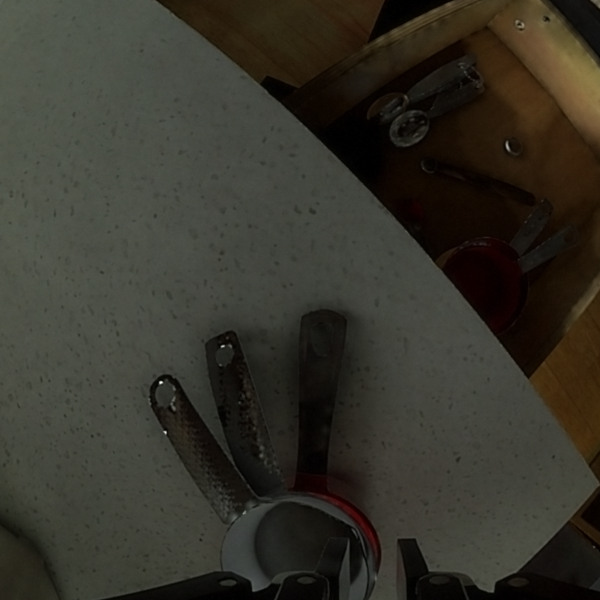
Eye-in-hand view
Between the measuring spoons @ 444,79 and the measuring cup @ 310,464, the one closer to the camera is the measuring cup.
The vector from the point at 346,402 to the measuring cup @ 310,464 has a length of 3.8 centimetres.
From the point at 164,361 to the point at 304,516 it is 9.2 centimetres.
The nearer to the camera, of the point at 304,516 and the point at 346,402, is the point at 304,516.
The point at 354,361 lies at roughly 16.8 centimetres from the camera.
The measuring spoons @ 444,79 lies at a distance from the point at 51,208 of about 33.9 centimetres.
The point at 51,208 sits 16.3 centimetres from the camera.
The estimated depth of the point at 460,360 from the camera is 16.8 centimetres.
